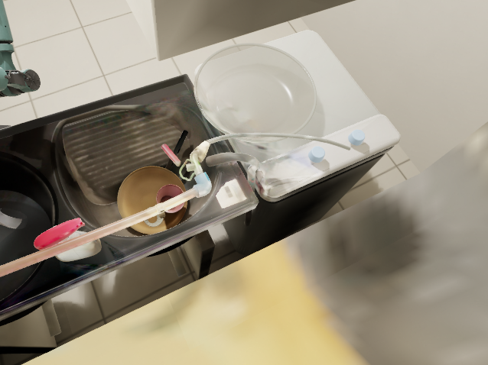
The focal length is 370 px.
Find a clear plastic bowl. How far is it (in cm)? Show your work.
Pixel: (275, 94)
Edges: (194, 88), (315, 88)
Apparent size = 315 - 194 = 121 px
Actual size ≈ 42.1 cm
Distance from the camera = focal length · actual size / apparent size = 370 · 42.1 / 121 = 128.7 cm
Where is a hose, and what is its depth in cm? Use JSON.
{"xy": [269, 134], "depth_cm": 107.2}
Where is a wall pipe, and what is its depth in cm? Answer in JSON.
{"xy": [141, 218], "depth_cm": 80.0}
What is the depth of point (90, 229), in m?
1.051
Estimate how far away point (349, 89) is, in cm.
138.2
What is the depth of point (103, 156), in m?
1.254
